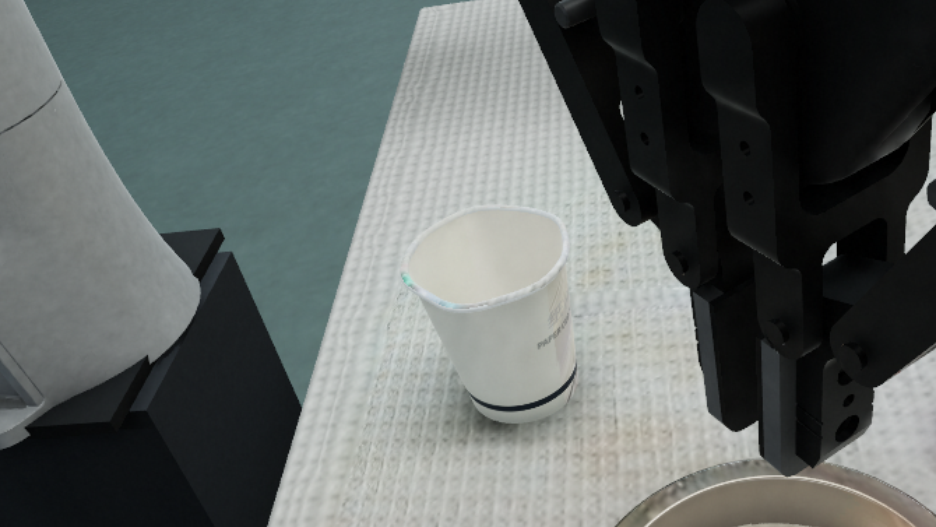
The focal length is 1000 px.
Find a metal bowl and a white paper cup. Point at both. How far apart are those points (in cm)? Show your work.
Metal bowl: at (854, 505), depth ≈ 36.2 cm
White paper cup: at (505, 302), depth ≈ 40.5 cm
Offset in the image plane ≈ 14.9 cm
Depth offset = 40.5 - 36.2 = 4.3 cm
Total distance = √(offset in the image plane² + depth offset²) = √(14.9² + 4.3²) = 15.5 cm
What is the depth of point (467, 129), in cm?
69.5
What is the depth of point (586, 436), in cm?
45.1
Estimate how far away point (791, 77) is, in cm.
14.0
